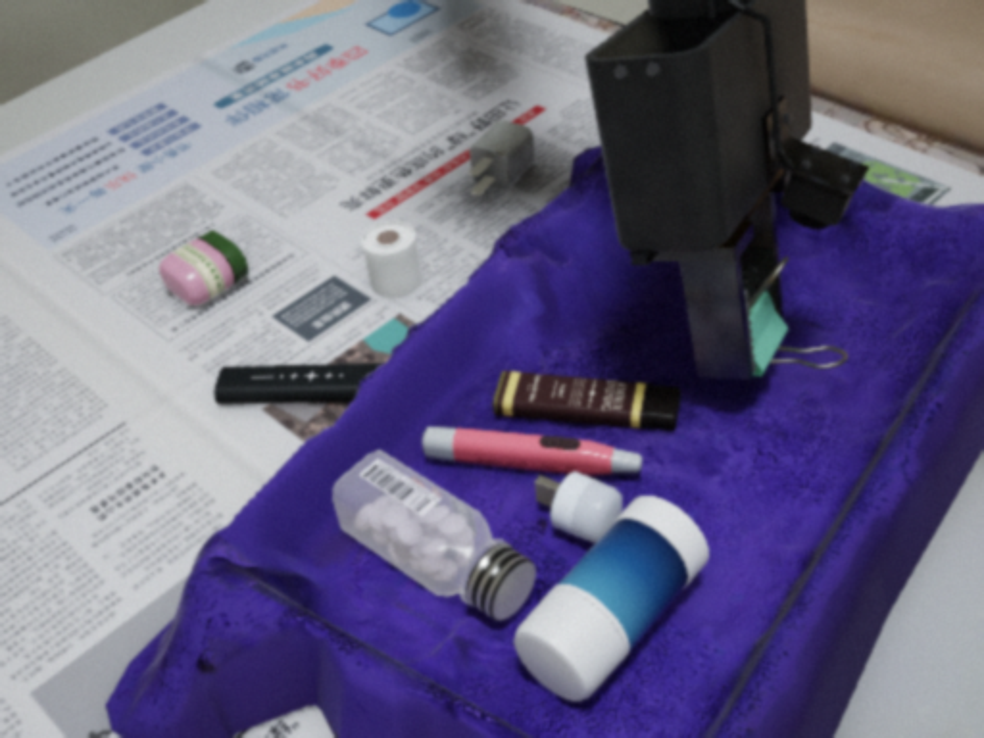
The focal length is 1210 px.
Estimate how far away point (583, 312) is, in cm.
59.5
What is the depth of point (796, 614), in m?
0.422
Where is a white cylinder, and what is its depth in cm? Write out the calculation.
Position in the image: (396, 273)
Edges: (385, 221), (397, 297)
Span in pixels = sqrt((397 - 385)^2 + (297 - 221)^2) = 77 px
Actual span: about 4.0 cm
Distance from the camera = focal length * actual span / span in pixels = 1210 * 4.0 / 77 = 62.9 cm
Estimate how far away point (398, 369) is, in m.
0.537
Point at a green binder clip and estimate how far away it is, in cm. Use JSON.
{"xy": [763, 312], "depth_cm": 53.3}
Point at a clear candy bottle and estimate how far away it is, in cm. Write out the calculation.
Position in the image: (439, 537)
Edges: (388, 561), (439, 486)
Span in pixels = sqrt((439 - 388)^2 + (561 - 486)^2) = 91 px
Actual span: about 3.7 cm
Distance from the camera = focal length * actual span / span in pixels = 1210 * 3.7 / 91 = 49.2 cm
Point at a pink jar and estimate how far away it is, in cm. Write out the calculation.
Position in the image: (193, 281)
Edges: (170, 289), (222, 255)
Span in pixels = sqrt((222 - 170)^2 + (289 - 255)^2) = 62 px
Actual span: about 3.3 cm
Distance from the camera = focal length * actual span / span in pixels = 1210 * 3.3 / 62 = 64.4 cm
